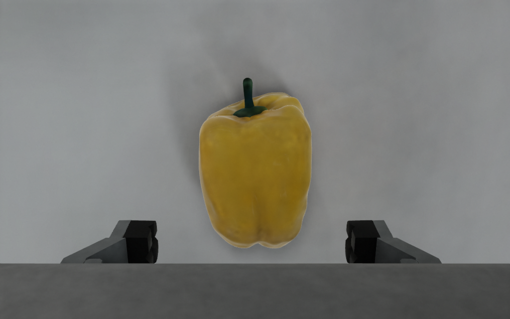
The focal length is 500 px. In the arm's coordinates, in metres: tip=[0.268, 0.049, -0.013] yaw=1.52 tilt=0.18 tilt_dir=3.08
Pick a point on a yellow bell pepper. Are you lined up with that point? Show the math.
Yellow bell pepper: at (265, 151)
Where the gripper would land: (252, 193)
Gap right in the image ≈ 0.007 m
Gap up in the image ≈ 0.024 m
Image right, in the arm's axes = (cos(yaw), sin(yaw)) = (cos(1.52), sin(1.52)) = (0.051, 0.999)
Image up, in the arm's axes = (-sin(yaw), cos(yaw)) = (-0.999, 0.051)
Move = gap right × image right + gap up × image up = 0.007 × (0.051, 0.999) + 0.024 × (-0.999, 0.051) = (-0.024, 0.008) m
New position = tip + move = (0.268, 0.049) + (-0.024, 0.008) = (0.244, 0.057) m
Length of the move = √((-0.024)² + 0.008²) = 0.025 m
Lined up (within 0.02 m)? 0.025 ≥ 0.02, so no
